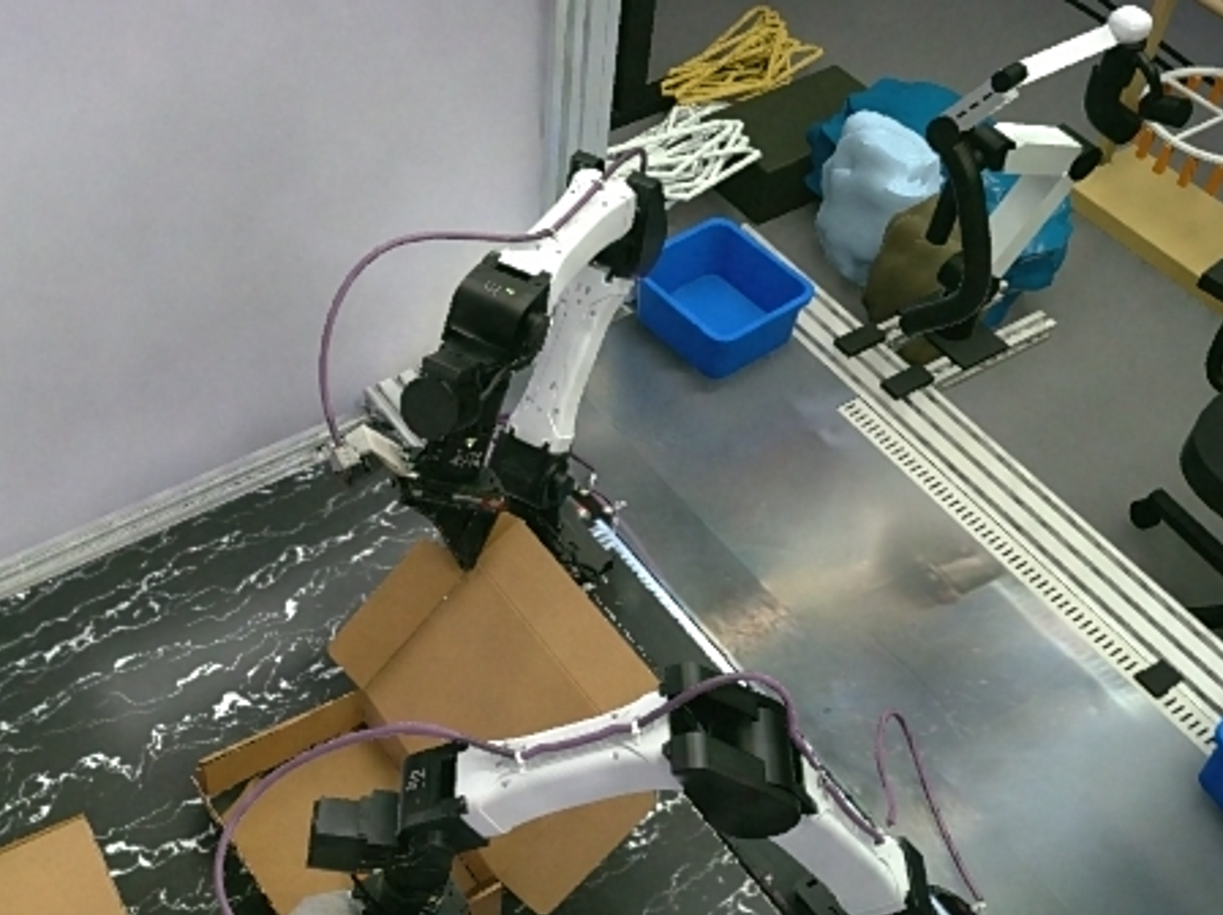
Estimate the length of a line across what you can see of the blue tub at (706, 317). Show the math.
Physical size ≈ 18.0 cm
Edges: (678, 353), (763, 245)
Size in the image = sqrt((763 - 678)^2 + (353 - 245)^2) = 137 px
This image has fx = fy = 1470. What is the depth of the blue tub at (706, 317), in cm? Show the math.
Distance = focal length * physical size / size in the image = 1470 * 18.0 / 137 = 193.1 cm
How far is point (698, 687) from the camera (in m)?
1.063
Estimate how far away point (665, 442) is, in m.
1.800
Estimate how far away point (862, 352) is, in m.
1.897
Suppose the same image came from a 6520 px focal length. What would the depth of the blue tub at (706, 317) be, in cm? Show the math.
Distance = focal length * physical size / size in the image = 6520 * 18.0 / 137 = 856.6 cm
